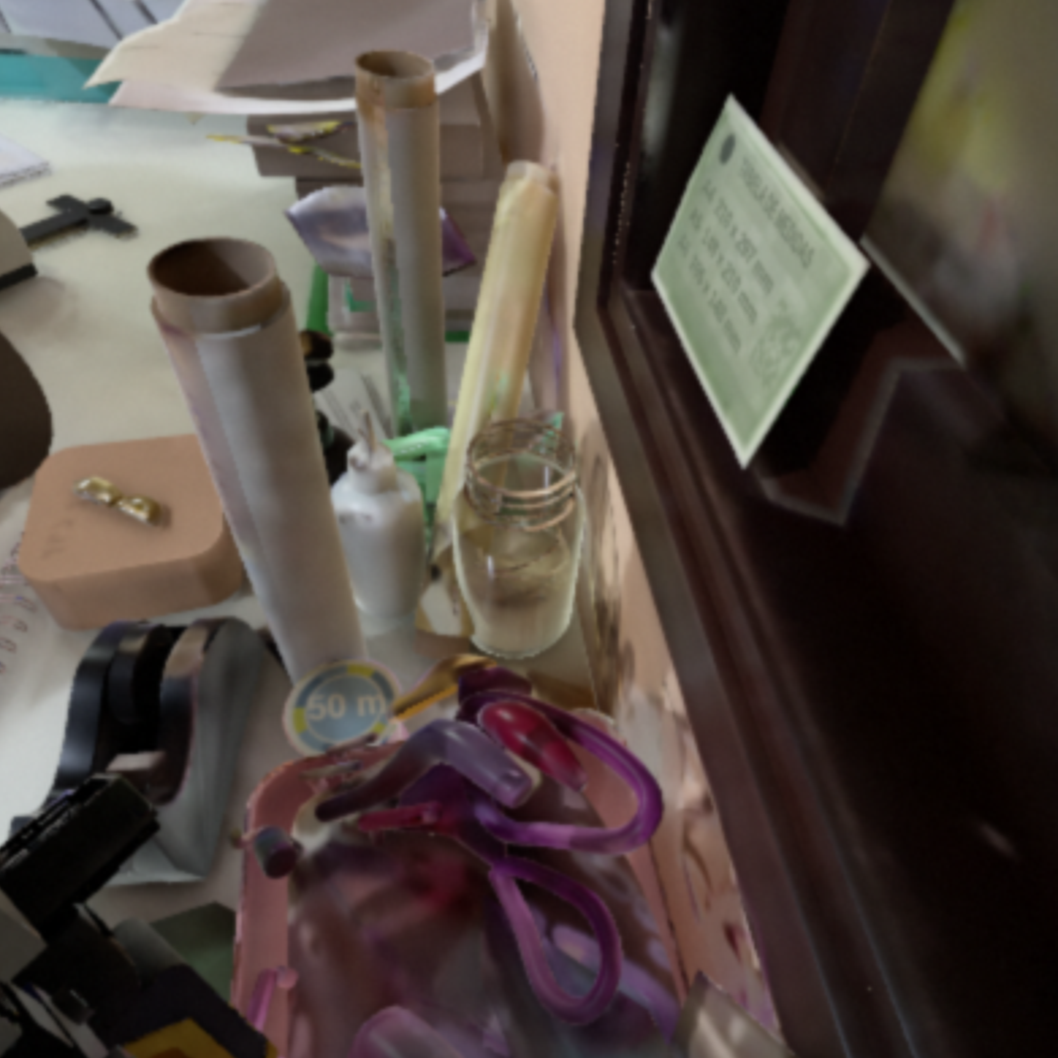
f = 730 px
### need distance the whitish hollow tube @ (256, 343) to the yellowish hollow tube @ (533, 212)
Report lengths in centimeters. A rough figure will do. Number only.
22

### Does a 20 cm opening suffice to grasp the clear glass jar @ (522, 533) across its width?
Yes.

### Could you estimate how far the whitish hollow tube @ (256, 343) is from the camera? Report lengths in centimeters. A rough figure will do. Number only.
22

